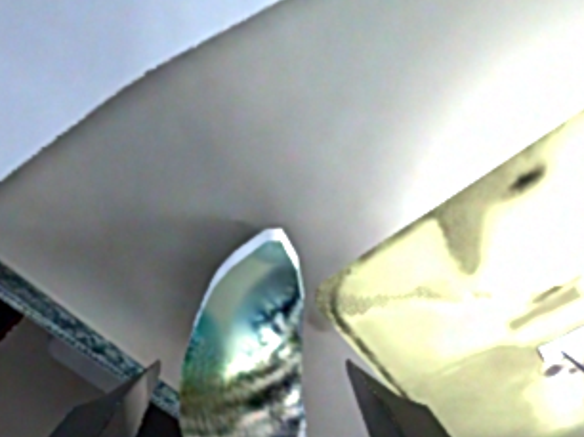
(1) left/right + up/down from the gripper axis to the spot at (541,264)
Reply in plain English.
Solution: The in-plane displacement from the gripper axis to the spot at (541,264) amounts to 12 centimetres right and 4 centimetres up.
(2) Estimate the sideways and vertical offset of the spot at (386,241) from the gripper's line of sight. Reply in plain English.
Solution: Lining up the fingers on the spot at (386,241) means moving them 5 centimetres right and 5 centimetres up.
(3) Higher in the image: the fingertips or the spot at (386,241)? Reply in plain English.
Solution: The spot at (386,241) is higher in the image.
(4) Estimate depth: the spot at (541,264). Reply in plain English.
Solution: The image puts the spot at (541,264) at a depth of 12 centimetres.
